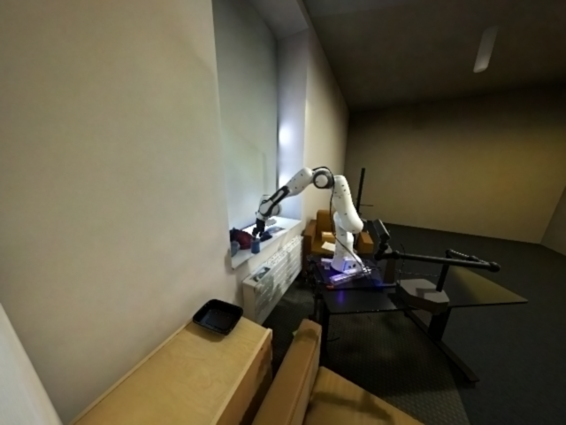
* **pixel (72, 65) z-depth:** 478 mm
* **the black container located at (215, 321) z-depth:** 813 mm
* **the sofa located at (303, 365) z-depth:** 673 mm
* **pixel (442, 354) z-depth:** 1363 mm
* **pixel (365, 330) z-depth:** 1558 mm
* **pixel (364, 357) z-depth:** 1337 mm
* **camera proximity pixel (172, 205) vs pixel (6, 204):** Pixel (6, 204)
